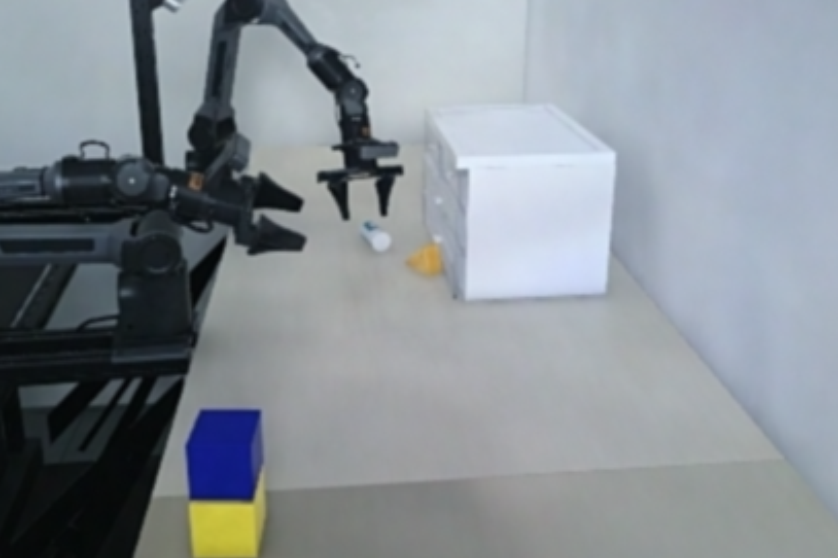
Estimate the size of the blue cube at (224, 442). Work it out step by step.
True size: about 8.1 cm
Edges: (224, 409), (224, 499)
Size in pixels = 499 - 409 = 90 px
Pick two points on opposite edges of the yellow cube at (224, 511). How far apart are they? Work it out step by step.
True size: about 7.6 cm
Edges: (189, 511), (265, 511)
Size in pixels = 265 - 189 = 76 px
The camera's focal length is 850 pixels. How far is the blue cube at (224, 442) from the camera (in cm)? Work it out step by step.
Distance from the camera = focal length * true size / size in pixels = 850 * 8.1 / 90 = 76.5 cm
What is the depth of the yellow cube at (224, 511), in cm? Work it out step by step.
Distance from the camera = focal length * true size / size in pixels = 850 * 7.6 / 76 = 85.0 cm
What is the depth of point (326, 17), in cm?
212.2
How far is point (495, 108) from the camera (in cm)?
159.5
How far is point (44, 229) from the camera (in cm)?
109.9
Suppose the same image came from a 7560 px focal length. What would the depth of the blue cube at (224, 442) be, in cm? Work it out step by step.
Distance from the camera = focal length * true size / size in pixels = 7560 * 8.1 / 90 = 680.4 cm
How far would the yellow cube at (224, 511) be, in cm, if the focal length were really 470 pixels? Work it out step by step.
Distance from the camera = focal length * true size / size in pixels = 470 * 7.6 / 76 = 47.0 cm
